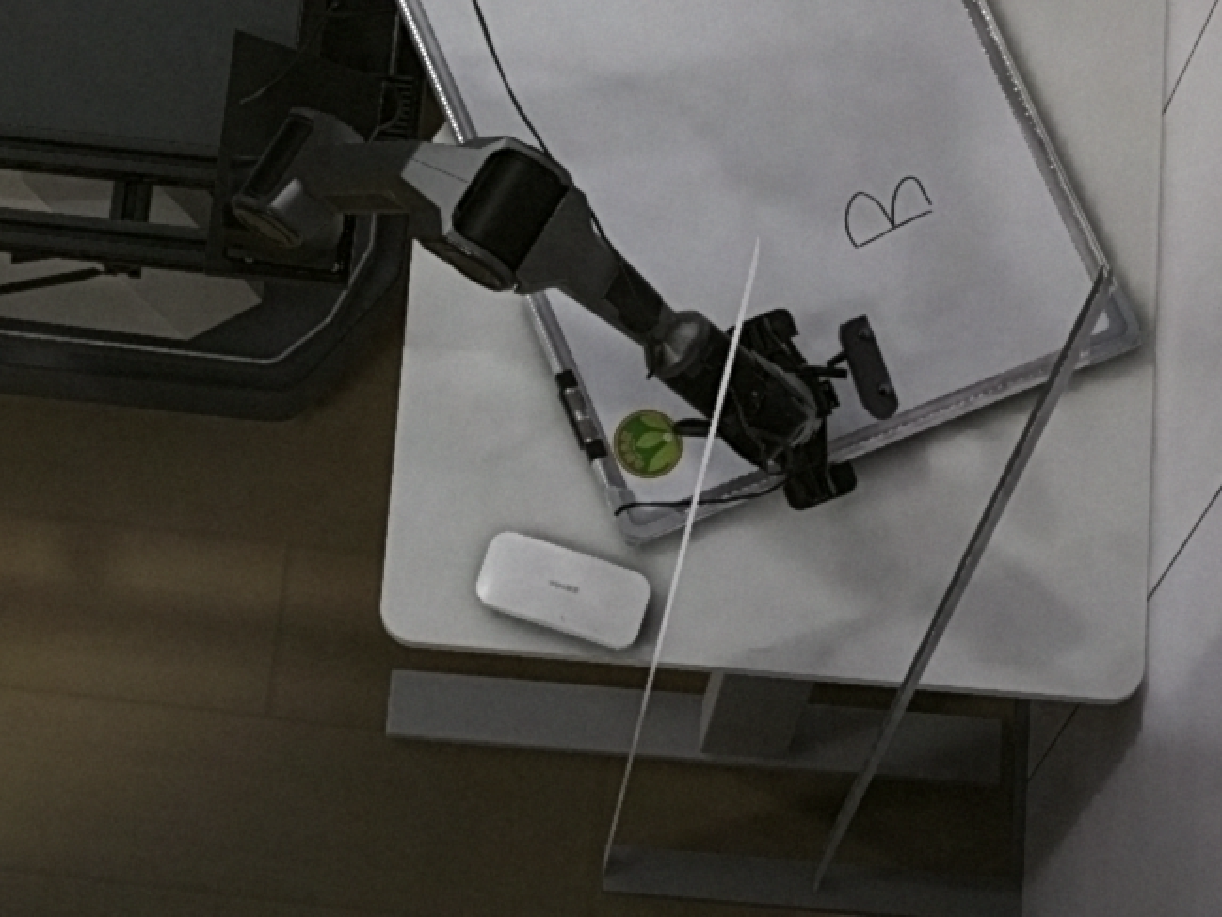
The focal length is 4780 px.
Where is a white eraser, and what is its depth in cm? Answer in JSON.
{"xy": [616, 607], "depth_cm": 368.6}
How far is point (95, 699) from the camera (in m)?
4.46
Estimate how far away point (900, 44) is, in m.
3.86
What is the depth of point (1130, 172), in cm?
384.5
